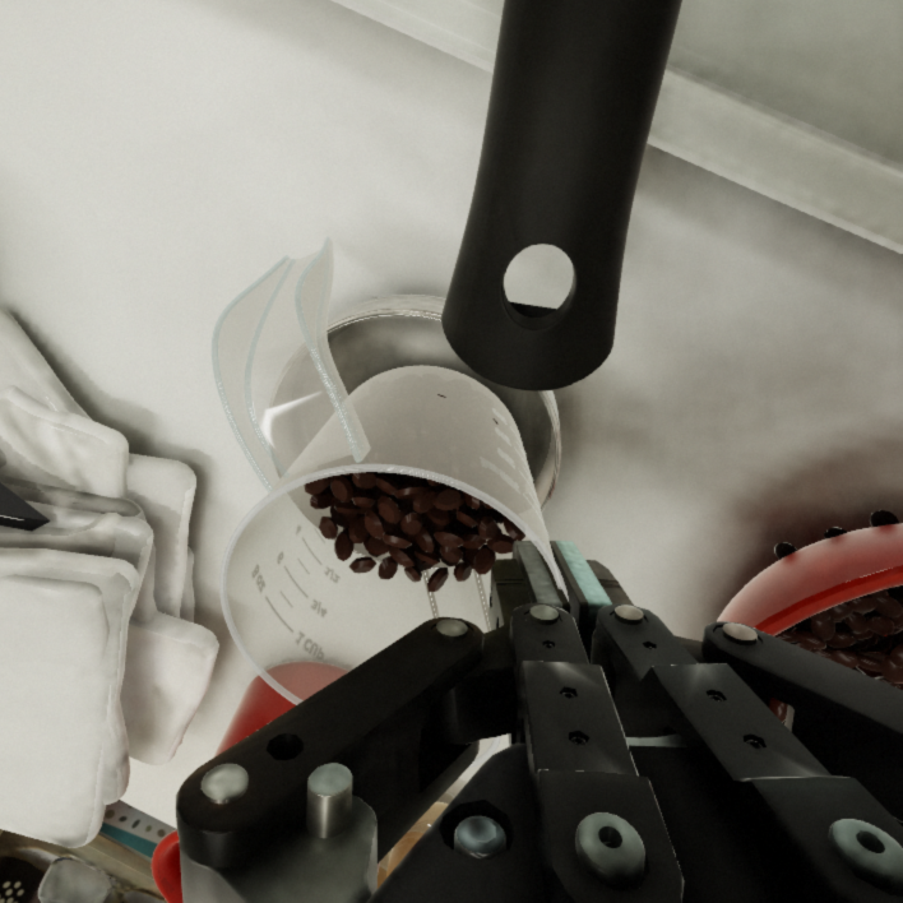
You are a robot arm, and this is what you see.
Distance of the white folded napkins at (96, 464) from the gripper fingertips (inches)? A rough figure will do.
6
